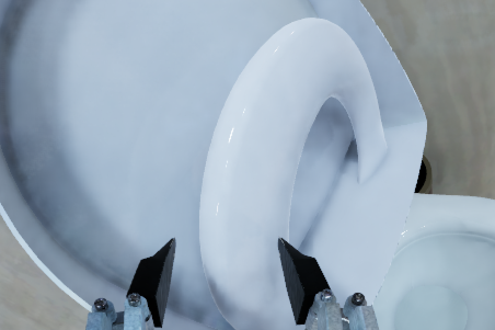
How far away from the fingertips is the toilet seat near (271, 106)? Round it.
8 cm
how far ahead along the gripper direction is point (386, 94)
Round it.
21 cm
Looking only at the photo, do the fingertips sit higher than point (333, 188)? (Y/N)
N
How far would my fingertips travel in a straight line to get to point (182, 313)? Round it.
12 cm
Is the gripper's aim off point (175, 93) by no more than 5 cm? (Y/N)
N
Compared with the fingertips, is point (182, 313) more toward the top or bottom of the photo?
Bottom
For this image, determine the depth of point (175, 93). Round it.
21 cm
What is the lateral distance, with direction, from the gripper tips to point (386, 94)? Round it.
Right by 25 cm
